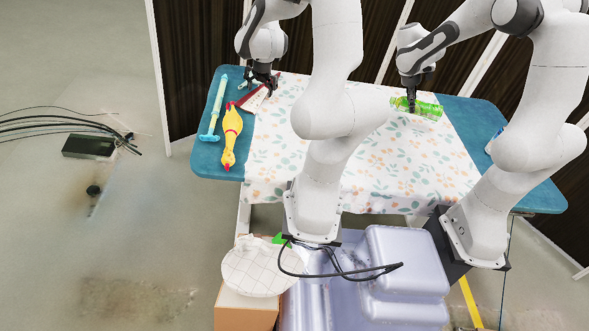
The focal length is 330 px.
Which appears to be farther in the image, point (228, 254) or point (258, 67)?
point (258, 67)

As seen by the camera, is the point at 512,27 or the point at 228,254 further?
the point at 228,254

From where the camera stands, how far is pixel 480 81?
74.10 inches

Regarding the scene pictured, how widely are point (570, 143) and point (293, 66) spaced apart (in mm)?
1433

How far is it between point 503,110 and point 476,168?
817mm

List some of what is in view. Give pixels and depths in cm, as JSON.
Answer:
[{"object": "green plastic bottle", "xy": [421, 111], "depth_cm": 136.4}, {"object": "yellow rubber chicken", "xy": [229, 120], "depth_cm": 115.8}, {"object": "dark rectangular box", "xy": [93, 149], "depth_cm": 193.7}, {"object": "blue green toy water gun", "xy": [216, 137], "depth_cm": 114.2}]

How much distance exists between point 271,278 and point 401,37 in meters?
0.96

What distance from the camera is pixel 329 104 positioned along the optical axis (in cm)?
71.8

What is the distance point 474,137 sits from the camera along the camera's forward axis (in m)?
1.46

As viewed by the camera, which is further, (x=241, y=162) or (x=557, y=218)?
(x=557, y=218)

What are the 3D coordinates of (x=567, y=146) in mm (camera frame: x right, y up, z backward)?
(639, 45, -792)

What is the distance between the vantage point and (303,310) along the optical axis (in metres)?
1.14

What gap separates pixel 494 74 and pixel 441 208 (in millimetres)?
1146

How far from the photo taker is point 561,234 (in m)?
1.93

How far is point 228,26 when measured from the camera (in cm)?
177.0

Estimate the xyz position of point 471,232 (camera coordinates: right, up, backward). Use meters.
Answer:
(0.504, -0.190, -0.956)

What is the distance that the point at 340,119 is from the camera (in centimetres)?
73.6

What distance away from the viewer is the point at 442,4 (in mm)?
1848
